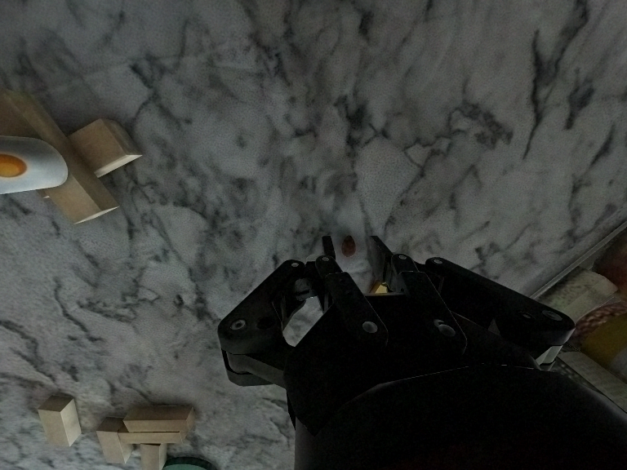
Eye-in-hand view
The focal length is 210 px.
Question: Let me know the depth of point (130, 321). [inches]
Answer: 8.3

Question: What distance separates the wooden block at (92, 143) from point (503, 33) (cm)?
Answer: 27.6

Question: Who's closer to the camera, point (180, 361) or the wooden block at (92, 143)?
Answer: wooden block at (92, 143)

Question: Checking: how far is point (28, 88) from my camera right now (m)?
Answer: 0.137

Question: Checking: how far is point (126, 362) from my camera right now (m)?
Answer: 0.231

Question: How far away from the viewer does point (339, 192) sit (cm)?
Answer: 16.6

